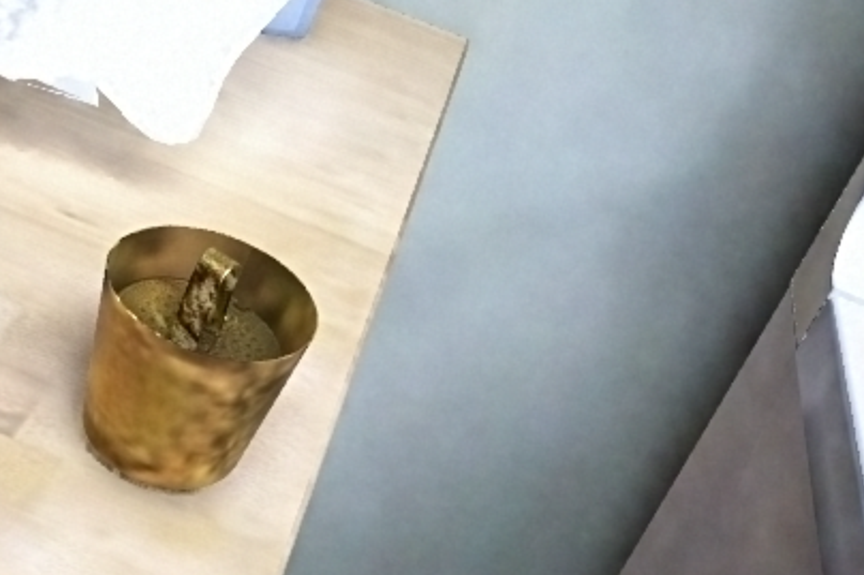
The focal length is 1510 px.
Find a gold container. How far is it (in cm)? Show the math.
Pixel: (199, 417)
Endpoints: (122, 472), (238, 239)
Apparent span = sqrt((238 - 122)^2 + (472 - 239)^2) = 260 px
Real span: about 8.6 cm
Distance from the camera = focal length * real span / apparent span = 1510 * 8.6 / 260 = 49.9 cm
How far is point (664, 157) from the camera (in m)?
0.904
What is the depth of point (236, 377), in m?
0.447
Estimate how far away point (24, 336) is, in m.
0.526
